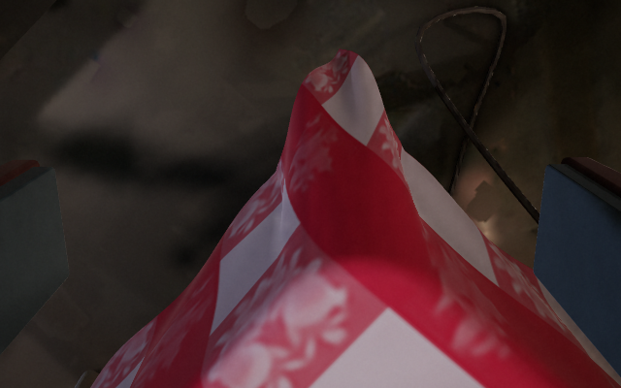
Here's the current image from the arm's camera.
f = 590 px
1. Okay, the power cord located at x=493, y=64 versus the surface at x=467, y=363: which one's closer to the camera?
the surface at x=467, y=363
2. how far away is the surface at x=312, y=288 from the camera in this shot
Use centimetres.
29.1 cm
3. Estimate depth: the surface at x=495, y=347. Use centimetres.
30.2 cm
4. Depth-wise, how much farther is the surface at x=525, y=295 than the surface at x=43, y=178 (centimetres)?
32.1 cm
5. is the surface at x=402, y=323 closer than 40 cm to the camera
yes
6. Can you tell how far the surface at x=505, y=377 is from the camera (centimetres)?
30.5 cm
